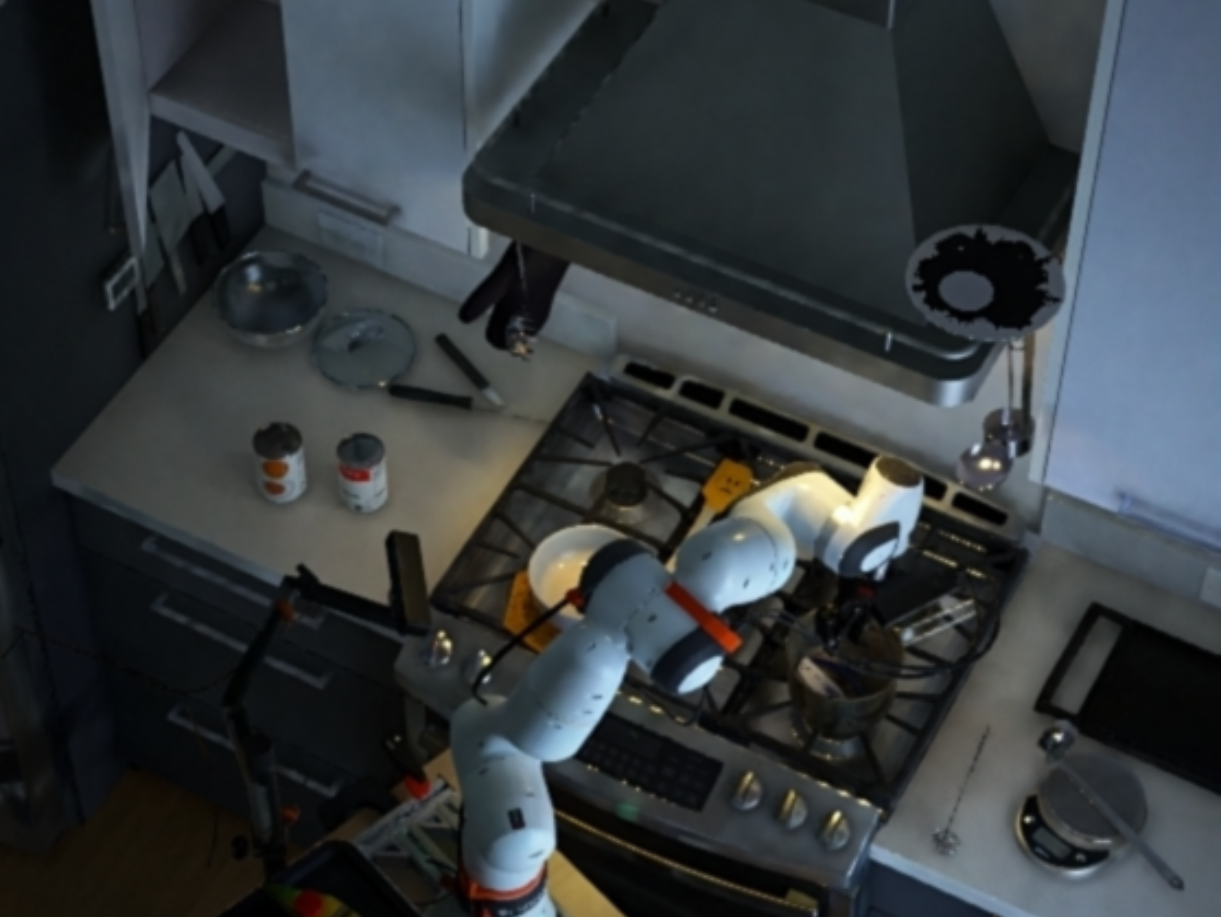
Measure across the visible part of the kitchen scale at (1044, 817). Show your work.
Physical span ≈ 15.3 cm
Edge pixels: (1026, 794), (1100, 872)
Span in the image = sqrt((1100 - 1026)^2 + (872 - 794)^2) = 108 px
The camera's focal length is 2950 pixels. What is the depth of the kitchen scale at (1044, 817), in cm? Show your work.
Depth = focal length * physical span / span in the image = 2950 * 15.3 / 108 = 417.9 cm
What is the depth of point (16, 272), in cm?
443.0
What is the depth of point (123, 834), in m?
5.316
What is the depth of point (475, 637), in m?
4.462
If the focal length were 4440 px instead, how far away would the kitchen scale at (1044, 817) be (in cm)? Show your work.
Depth = focal length * physical span / span in the image = 4440 * 15.3 / 108 = 629.0 cm
